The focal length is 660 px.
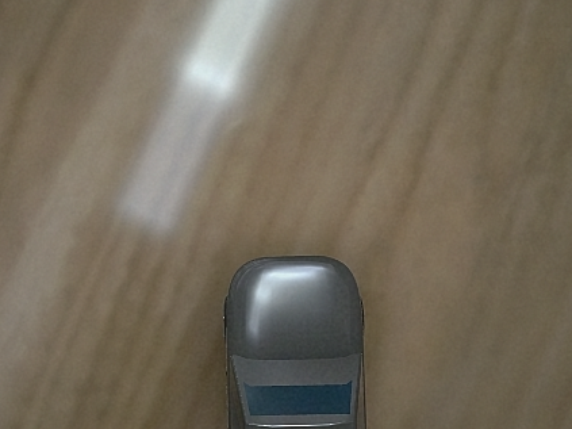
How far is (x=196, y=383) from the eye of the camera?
5.76 inches

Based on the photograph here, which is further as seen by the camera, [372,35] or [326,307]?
[372,35]

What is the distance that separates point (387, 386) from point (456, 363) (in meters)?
0.02

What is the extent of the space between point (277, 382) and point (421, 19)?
0.09m

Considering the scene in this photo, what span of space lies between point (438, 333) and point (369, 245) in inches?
0.99

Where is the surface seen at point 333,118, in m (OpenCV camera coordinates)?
(0.011, -0.022, 0.154)

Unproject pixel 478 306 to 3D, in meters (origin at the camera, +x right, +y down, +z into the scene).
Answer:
(0.043, 0.021, 0.151)

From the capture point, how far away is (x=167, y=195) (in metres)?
0.15

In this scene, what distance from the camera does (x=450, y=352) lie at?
0.15m

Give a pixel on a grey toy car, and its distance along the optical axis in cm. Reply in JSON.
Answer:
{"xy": [322, 390], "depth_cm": 12.8}

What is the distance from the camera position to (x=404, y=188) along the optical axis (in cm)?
15.3

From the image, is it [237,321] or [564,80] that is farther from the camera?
[564,80]

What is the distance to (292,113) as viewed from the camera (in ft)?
0.51

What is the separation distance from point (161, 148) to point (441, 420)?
89 millimetres

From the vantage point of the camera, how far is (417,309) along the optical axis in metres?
0.15

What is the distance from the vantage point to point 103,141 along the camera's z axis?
0.15m

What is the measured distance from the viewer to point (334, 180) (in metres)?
0.15
